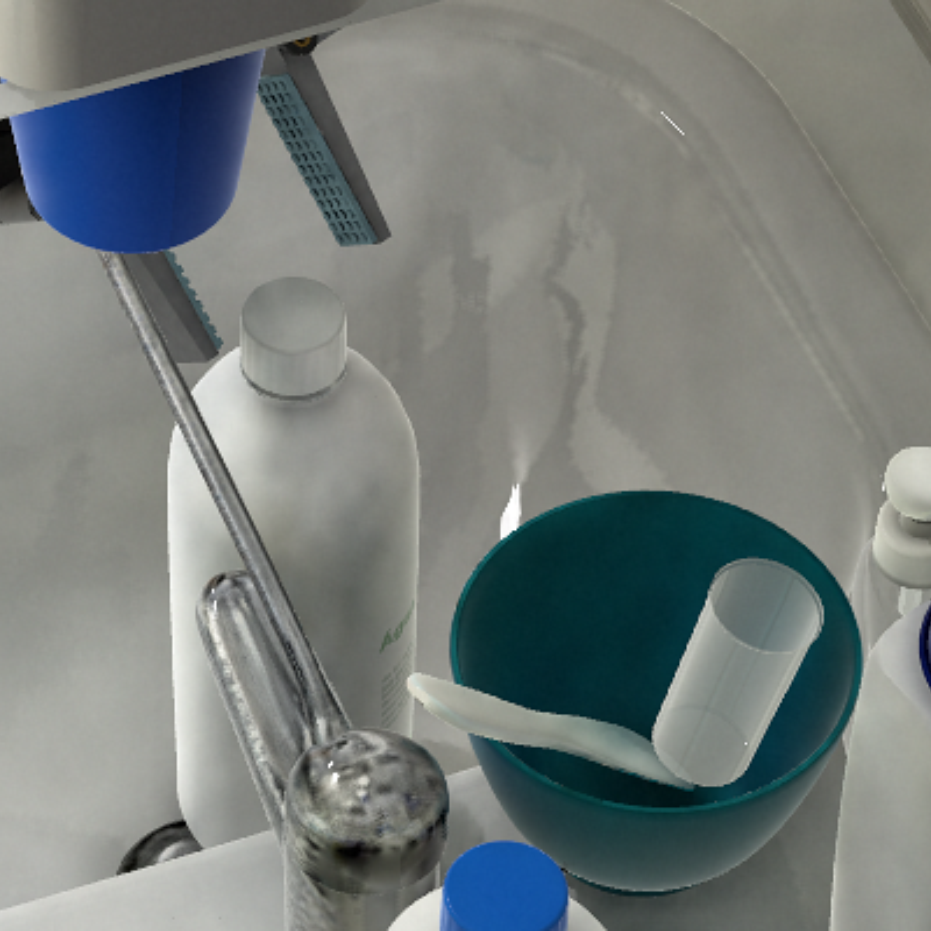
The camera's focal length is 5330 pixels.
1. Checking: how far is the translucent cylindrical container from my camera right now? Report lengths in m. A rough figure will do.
1.6 meters
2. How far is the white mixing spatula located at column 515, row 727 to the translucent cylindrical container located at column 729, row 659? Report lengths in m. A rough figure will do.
0.1 meters
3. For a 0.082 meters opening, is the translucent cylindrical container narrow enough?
yes
